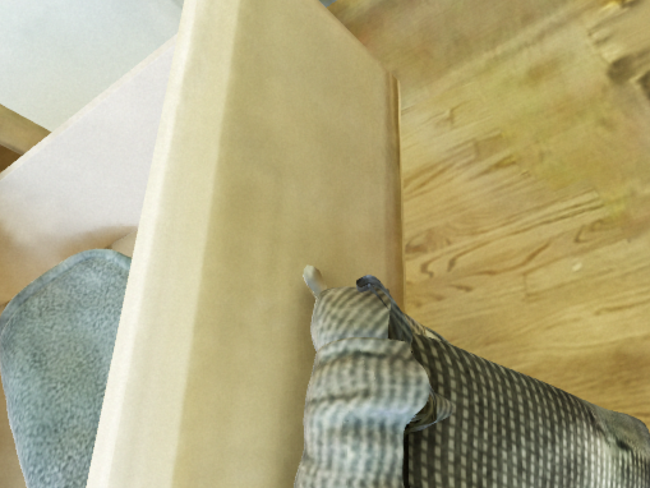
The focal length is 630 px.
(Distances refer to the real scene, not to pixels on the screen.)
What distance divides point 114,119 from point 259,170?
0.18 m

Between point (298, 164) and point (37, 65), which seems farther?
point (37, 65)

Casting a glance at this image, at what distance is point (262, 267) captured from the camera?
0.24m

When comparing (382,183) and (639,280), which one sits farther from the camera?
(639,280)

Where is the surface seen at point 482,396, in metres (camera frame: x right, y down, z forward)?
(0.064, 0.062, 0.253)

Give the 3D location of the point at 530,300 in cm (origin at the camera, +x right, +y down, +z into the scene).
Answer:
(36.2, 10.0, 109.0)

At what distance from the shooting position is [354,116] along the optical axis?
1.105ft

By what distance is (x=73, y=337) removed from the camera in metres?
0.45

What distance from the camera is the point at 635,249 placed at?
1.00 metres

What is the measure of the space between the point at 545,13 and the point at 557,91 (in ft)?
0.72

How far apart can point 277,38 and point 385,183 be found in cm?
9.0

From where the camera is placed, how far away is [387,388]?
20.1 cm

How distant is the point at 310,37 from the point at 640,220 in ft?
2.84

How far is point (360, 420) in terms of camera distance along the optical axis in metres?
0.20

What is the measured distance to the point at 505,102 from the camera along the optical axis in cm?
132.5

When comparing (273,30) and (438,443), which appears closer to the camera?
(438,443)

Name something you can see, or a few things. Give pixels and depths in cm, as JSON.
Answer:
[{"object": "gray towel", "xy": [425, 443], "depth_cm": 22.5}]

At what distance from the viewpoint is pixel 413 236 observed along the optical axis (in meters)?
1.34
